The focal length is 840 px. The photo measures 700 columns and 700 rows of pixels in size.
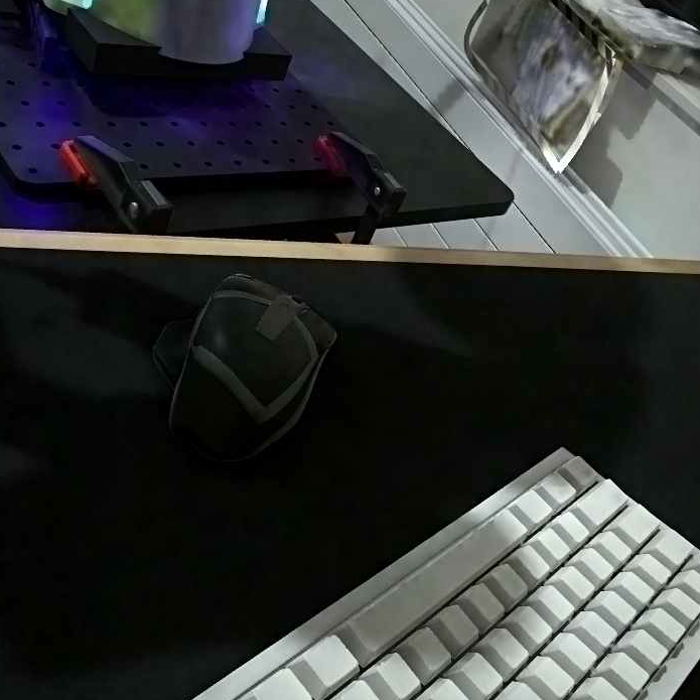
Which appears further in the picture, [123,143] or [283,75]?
[283,75]

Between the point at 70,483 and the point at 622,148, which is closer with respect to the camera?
the point at 70,483

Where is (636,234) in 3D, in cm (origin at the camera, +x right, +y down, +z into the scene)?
(42.3, -17.1, 124.3)

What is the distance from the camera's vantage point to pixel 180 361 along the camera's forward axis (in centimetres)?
40.9

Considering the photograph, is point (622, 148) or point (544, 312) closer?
point (544, 312)

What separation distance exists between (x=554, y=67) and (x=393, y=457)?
36.41 inches

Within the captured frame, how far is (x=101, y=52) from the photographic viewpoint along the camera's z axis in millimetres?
583

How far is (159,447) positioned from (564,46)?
1000 mm

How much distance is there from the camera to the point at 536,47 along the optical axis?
1225 millimetres

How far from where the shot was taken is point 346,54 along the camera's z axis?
89.2 cm

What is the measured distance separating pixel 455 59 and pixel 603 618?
1.269 meters

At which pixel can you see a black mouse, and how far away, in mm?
(222, 372), 379 mm

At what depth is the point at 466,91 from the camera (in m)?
1.384

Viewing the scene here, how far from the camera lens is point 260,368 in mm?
386

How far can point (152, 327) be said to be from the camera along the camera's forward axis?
43.2cm

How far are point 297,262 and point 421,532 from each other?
0.657 ft

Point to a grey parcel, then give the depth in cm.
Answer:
[665,32], 118.8 cm

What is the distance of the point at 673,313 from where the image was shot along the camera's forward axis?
0.671m

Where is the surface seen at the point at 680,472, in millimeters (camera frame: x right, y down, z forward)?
(203, 76, 515)
